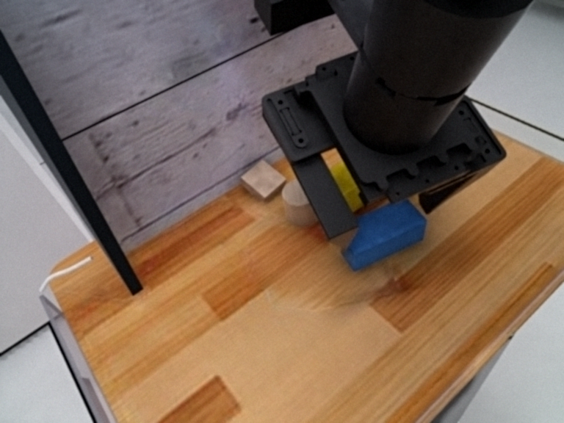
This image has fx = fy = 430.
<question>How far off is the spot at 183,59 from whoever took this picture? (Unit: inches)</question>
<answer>12.0</answer>
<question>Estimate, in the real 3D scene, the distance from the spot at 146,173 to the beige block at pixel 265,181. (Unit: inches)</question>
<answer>4.2</answer>
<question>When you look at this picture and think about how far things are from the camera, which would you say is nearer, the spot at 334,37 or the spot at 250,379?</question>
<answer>spot at 250,379</answer>
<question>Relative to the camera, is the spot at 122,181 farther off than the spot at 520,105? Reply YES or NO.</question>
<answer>NO</answer>
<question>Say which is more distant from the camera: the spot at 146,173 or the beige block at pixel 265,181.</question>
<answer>beige block at pixel 265,181</answer>
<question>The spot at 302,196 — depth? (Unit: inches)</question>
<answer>13.9</answer>
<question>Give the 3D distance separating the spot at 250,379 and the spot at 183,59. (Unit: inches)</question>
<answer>9.0</answer>
